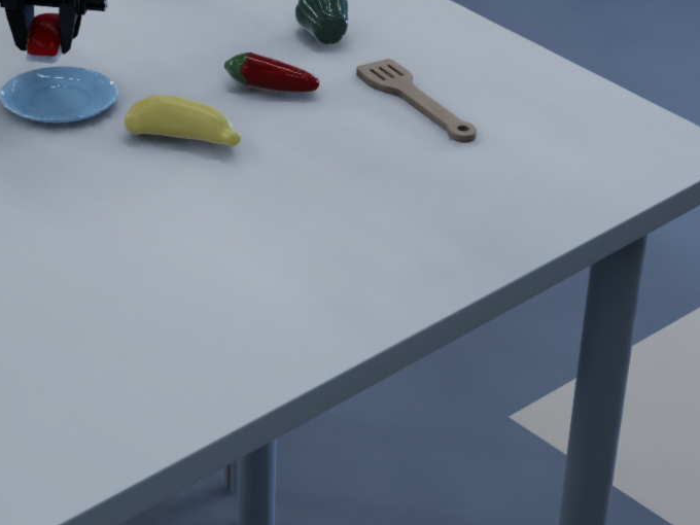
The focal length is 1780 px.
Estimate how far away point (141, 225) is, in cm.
128.8
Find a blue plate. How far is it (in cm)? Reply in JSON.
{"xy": [37, 94], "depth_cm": 145.2}
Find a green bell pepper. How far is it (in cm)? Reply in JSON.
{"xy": [324, 19], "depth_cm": 154.4}
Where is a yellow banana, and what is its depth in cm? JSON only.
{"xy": [152, 117], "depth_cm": 138.6}
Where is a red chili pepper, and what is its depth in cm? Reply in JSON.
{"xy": [245, 68], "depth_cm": 146.9}
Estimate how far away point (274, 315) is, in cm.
119.7
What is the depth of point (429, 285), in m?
1.238
